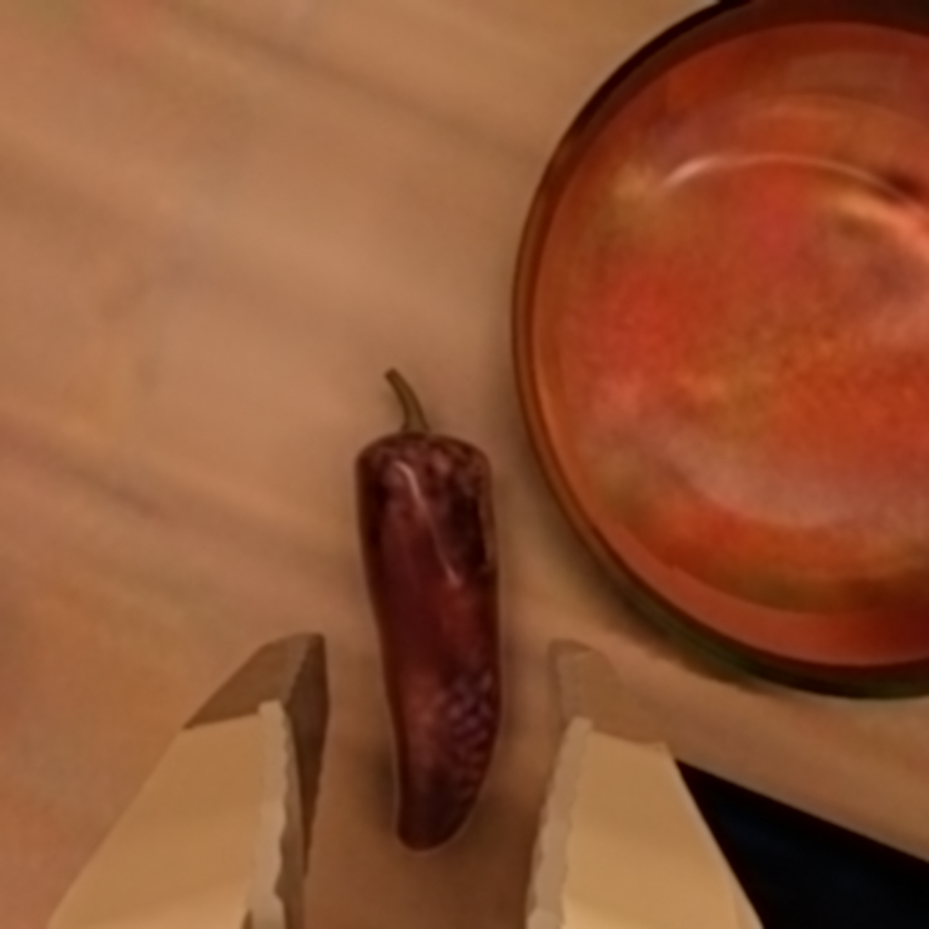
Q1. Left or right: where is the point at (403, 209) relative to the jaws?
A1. Left.

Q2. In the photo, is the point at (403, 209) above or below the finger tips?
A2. Above.

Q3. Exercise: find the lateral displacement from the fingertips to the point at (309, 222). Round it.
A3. Left 0.04 m.

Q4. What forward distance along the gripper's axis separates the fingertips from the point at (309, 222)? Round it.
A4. 0.10 m.

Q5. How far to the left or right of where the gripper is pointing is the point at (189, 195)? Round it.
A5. Left 0.08 m.

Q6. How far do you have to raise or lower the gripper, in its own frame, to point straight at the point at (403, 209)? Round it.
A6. Up 0.11 m.

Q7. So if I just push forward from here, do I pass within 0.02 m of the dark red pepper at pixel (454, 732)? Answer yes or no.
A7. No.

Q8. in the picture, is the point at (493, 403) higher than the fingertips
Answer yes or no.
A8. Yes.

